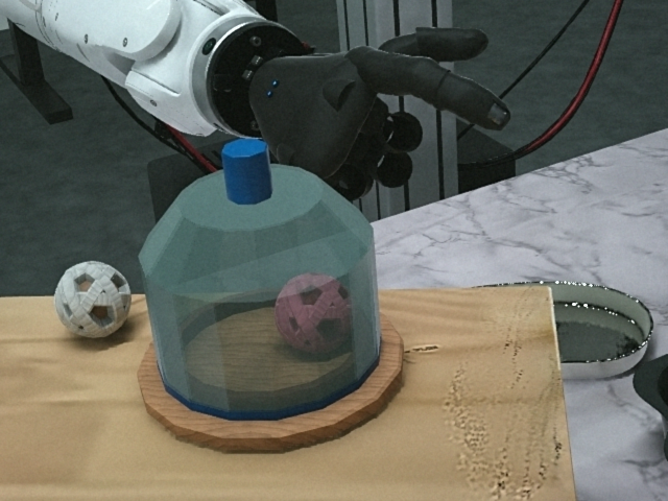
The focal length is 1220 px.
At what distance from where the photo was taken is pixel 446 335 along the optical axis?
0.650 metres

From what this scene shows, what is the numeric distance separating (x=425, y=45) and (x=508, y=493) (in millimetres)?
338

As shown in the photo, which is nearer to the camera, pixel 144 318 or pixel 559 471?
pixel 559 471

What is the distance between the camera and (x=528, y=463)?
0.551m

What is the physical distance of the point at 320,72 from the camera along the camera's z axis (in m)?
0.732

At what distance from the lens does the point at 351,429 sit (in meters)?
0.584

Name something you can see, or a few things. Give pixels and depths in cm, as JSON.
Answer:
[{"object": "cake board", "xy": [165, 411], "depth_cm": 59.1}, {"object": "dome", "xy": [267, 312], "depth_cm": 54.9}, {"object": "white ball", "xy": [88, 300], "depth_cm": 65.0}]

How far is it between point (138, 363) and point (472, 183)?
89.9 centimetres

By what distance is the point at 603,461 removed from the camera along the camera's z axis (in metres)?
0.831

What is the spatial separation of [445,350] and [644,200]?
23.10 inches

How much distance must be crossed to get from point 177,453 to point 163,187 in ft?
3.173

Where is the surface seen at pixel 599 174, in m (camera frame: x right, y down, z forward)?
(0.267, -0.076, 1.222)

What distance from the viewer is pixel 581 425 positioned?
2.849 ft

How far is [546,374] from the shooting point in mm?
611

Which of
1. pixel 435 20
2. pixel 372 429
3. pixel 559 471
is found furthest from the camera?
pixel 435 20

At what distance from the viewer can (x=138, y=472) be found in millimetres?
568

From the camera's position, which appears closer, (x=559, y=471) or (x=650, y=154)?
(x=559, y=471)

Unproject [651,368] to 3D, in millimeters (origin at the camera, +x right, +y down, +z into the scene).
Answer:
(215, 80, 823)
